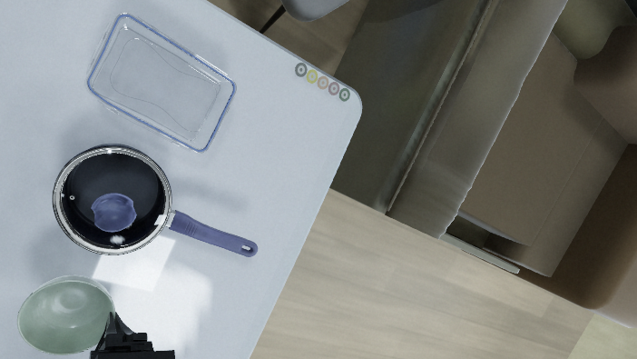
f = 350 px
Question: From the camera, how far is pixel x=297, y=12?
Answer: 948 mm

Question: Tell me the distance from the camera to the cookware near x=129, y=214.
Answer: 444 mm

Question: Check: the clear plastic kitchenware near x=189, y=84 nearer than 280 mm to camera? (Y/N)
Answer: N

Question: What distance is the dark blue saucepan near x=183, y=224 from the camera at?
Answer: 530 mm

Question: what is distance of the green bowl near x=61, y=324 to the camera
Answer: 482 mm

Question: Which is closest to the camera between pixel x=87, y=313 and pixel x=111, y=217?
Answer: pixel x=111, y=217

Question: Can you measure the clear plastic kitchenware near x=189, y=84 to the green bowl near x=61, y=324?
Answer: 441 mm

